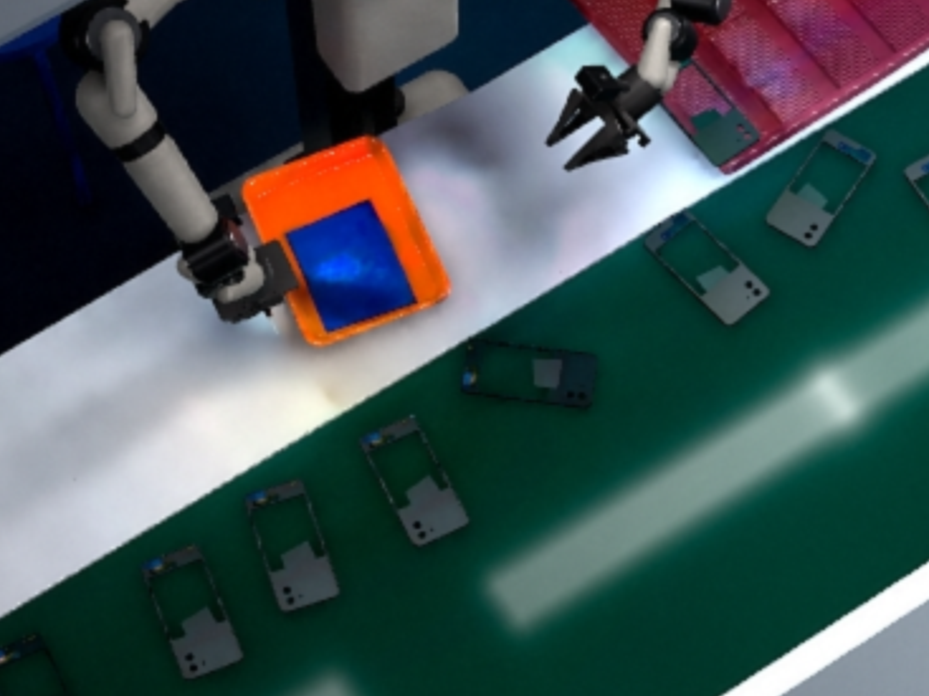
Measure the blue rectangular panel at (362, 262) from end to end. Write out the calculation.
Actual span ≈ 11.9 cm
Edges: (306, 286), (394, 249)
Span in pixels = sqrt((394 - 306)^2 + (286 - 249)^2) = 95 px
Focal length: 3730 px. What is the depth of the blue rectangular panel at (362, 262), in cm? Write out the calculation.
Distance from the camera = focal length * actual span / span in pixels = 3730 * 11.9 / 95 = 467.2 cm
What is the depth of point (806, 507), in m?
4.496
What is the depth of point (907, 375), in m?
4.585
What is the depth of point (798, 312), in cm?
462.0
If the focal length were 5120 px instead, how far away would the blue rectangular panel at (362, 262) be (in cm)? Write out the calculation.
Distance from the camera = focal length * actual span / span in pixels = 5120 * 11.9 / 95 = 641.3 cm
